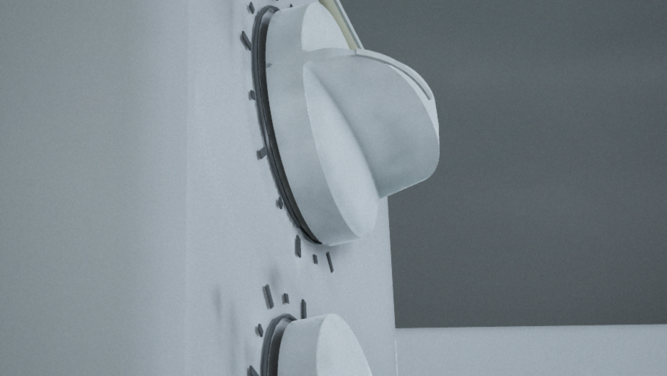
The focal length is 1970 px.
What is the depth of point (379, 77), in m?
0.392
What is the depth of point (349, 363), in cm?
36.6
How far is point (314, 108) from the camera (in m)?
0.386
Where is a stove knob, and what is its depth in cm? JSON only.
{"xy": [374, 129], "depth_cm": 40.2}
